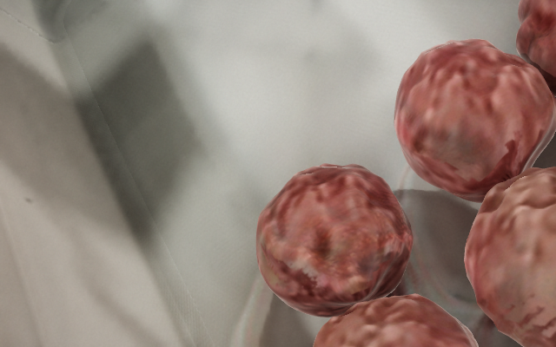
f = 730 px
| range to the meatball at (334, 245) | 270mm |
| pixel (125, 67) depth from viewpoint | 438mm |
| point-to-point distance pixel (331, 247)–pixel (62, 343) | 113mm |
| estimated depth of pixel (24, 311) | 289mm |
